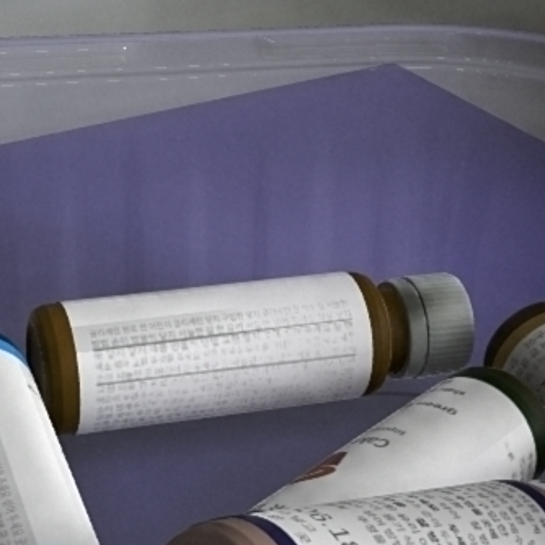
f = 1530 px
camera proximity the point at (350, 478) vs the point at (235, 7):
the point at (350, 478)
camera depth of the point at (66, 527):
203 mm
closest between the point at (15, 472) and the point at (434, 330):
the point at (15, 472)
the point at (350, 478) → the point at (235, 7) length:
284 mm
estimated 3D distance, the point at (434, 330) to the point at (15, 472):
88 mm
